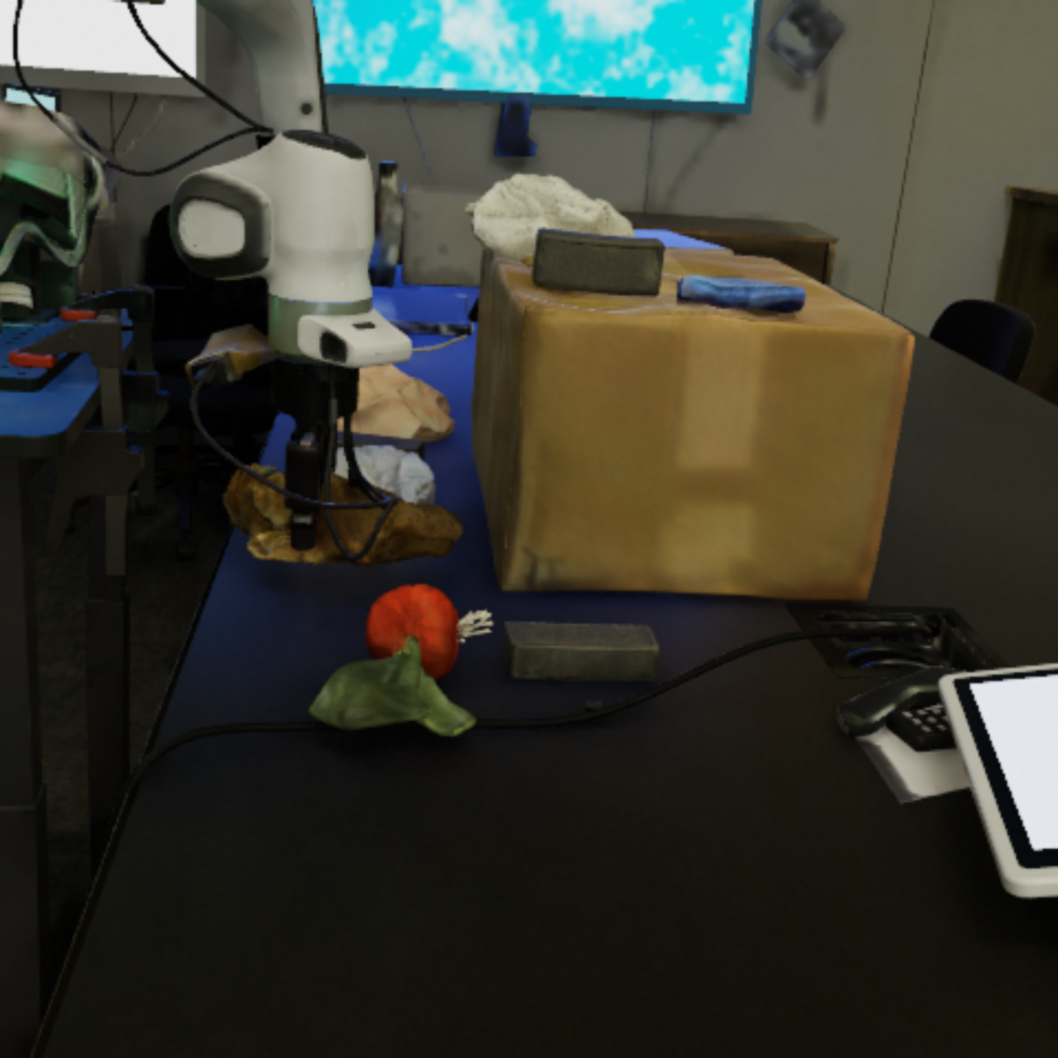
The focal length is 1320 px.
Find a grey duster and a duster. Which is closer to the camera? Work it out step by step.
Grey duster: pixel (585, 657), depth: about 106.0 cm
Duster: pixel (611, 274), depth: about 126.8 cm
Comparison: 106.0 < 126.8
Closer: grey duster
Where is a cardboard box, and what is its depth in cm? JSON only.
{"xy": [618, 424], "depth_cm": 119.3}
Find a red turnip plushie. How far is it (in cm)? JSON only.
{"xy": [351, 699], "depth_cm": 93.9}
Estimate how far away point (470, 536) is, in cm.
138.3
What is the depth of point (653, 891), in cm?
80.0
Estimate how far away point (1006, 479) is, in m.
1.696
